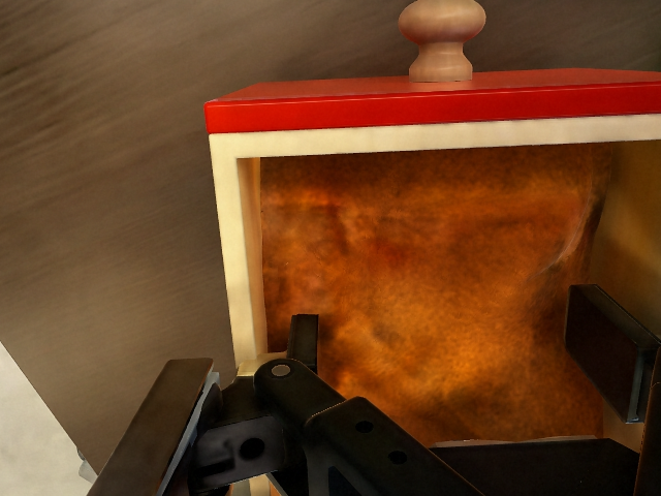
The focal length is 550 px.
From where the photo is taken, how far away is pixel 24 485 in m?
1.164

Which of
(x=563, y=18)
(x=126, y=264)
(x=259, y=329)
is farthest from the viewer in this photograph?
(x=126, y=264)

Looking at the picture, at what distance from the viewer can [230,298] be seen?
0.415ft

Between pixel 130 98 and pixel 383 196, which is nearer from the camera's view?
pixel 383 196

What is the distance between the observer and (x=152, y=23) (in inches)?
7.77

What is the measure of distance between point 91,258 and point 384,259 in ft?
0.456

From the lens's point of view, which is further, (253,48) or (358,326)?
(253,48)

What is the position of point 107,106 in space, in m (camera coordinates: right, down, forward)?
(-0.084, -0.053, 0.207)

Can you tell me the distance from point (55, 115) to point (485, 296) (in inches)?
6.74

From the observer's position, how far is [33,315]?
236 millimetres

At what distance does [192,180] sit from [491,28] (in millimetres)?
126

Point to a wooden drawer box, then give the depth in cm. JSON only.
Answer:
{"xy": [642, 213], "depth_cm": 14.4}

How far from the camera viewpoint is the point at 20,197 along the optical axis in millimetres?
219

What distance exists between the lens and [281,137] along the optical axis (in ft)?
0.375

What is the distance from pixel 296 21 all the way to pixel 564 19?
0.318 feet

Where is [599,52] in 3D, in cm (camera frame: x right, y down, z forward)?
(9.9, -7.2, 20.0)

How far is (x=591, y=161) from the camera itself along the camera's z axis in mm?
153

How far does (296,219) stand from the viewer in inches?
5.79
